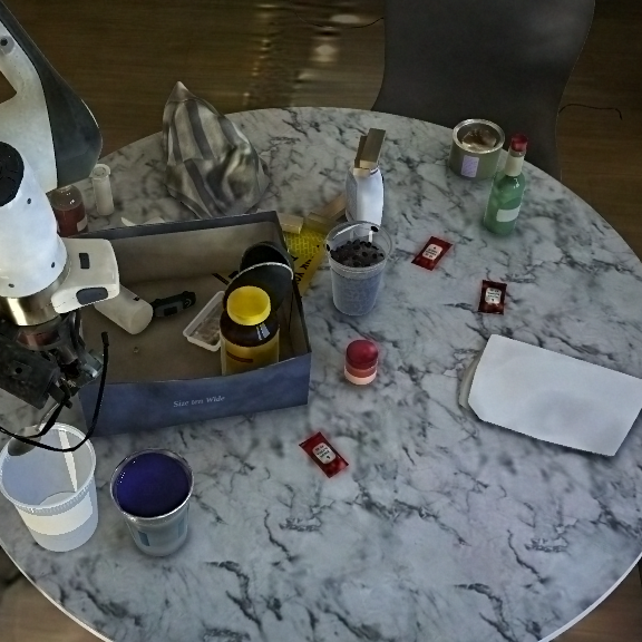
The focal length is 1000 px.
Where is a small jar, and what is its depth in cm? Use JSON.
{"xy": [363, 360], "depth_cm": 135.9}
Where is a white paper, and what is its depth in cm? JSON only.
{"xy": [600, 411], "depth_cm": 134.5}
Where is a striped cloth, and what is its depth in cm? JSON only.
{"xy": [229, 186], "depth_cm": 160.4}
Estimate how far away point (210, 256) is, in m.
1.513
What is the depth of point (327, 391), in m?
1.395
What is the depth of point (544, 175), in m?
1.663
